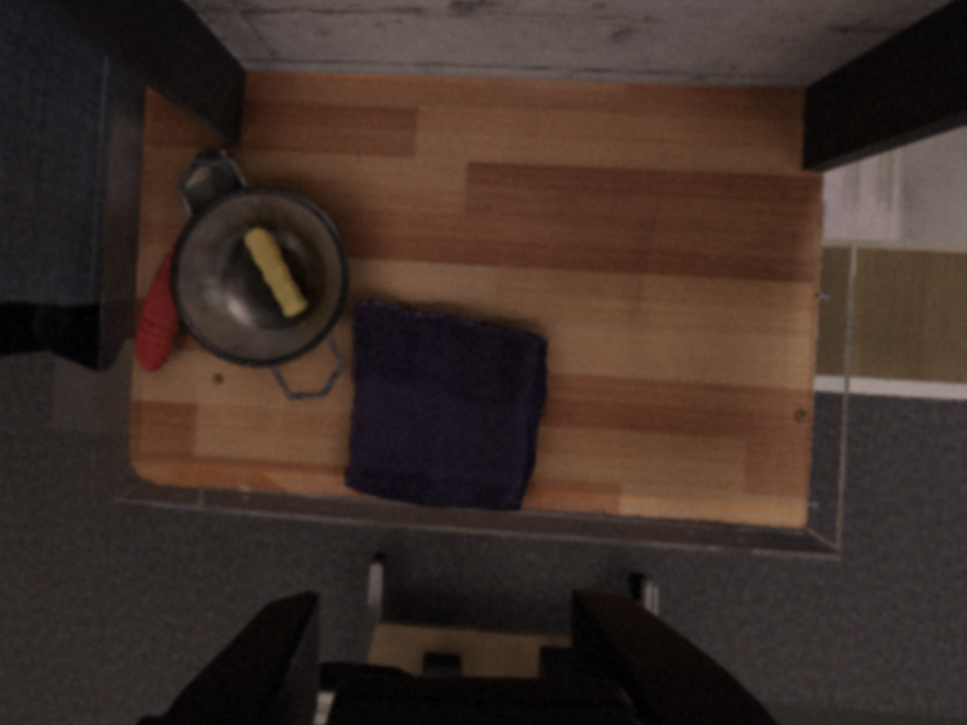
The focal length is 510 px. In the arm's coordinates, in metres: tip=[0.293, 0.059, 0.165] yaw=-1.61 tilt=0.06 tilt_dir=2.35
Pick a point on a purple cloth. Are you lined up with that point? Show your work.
Purple cloth: at (465, 433)
Going straight down, the gripper lands at: (449, 427)
Error right in the picture ≈ 0.010 m
Error up in the picture ≈ -0.004 m
Picture right, in the arm's axes = (cos(yaw), sin(yaw)) = (cos(-1.61), sin(-1.61)) = (-0.039, -0.999)
Picture up, in the arm's axes = (-sin(yaw), cos(yaw)) = (0.999, -0.039)
Move = error right × picture right + error up × picture up = 0.010 × (-0.039, -0.999) + (-0.004) × (0.999, -0.039) = (-0.004, -0.010) m
Target = tip + move = (0.293, 0.059) + (-0.004, -0.010) = (0.289, 0.049) m
Distance to move = √((-0.004)² + (-0.010)²) = 0.011 m
Lined up (within 0.02 m)? 0.011 < 0.02, so yes
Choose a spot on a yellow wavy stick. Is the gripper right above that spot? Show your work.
Yellow wavy stick: at (282, 286)
Going straight down, the gripper lands at: (449, 427)
Error right in the picture ≈ -0.093 m
Error up in the picture ≈ 0.078 m
Picture right, in the arm's axes = (cos(yaw), sin(yaw)) = (cos(-1.61), sin(-1.61)) = (-0.039, -0.999)
Picture up, in the arm's axes = (-sin(yaw), cos(yaw)) = (0.999, -0.039)
Move = error right × picture right + error up × picture up = -0.093 × (-0.039, -0.999) + 0.078 × (0.999, -0.039) = (0.082, 0.090) m
Target = tip + move = (0.293, 0.059) + (0.082, 0.090) = (0.375, 0.149) m
Distance to move = √(0.082² + 0.090²) = 0.122 m
Lined up (within 0.02 m)? 0.122 ≥ 0.02, so no
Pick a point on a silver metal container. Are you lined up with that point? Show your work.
Silver metal container: at (219, 322)
Going straight down, the gripper lands at: (449, 427)
Error right in the picture ≈ -0.130 m
Error up in the picture ≈ 0.059 m
Picture right, in the arm's axes = (cos(yaw), sin(yaw)) = (cos(-1.61), sin(-1.61)) = (-0.039, -0.999)
Picture up, in the arm's axes = (-sin(yaw), cos(yaw)) = (0.999, -0.039)
Move = error right × picture right + error up × picture up = -0.130 × (-0.039, -0.999) + 0.059 × (0.999, -0.039) = (0.064, 0.128) m
Target = tip + move = (0.293, 0.059) + (0.064, 0.128) = (0.357, 0.187) m
Distance to move = √(0.064² + 0.128²) = 0.143 m
Lined up (within 0.02 m)? 0.143 ≥ 0.02, so no
